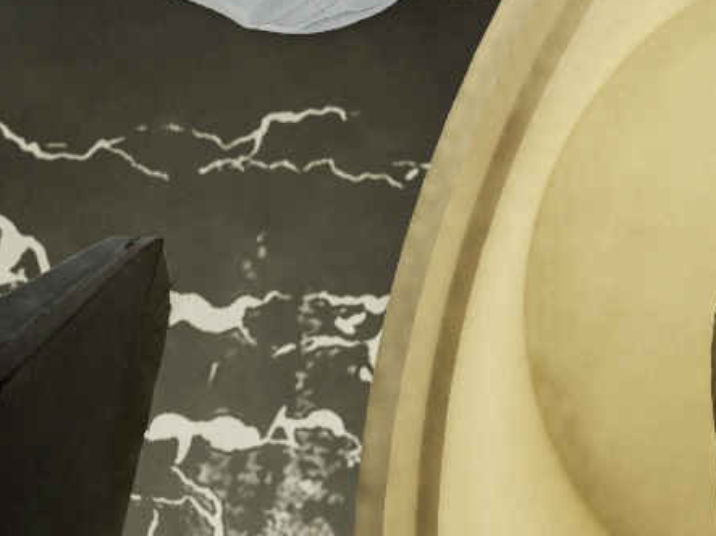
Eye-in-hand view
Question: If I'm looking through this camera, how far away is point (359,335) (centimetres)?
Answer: 37.7cm.

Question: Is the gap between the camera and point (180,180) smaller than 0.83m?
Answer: Yes.

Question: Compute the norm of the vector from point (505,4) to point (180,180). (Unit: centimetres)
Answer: 26.6cm.

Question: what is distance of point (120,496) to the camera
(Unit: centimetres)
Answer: 14.2cm.

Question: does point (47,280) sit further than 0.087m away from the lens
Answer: Yes.

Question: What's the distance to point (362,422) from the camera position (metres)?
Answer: 0.379m.

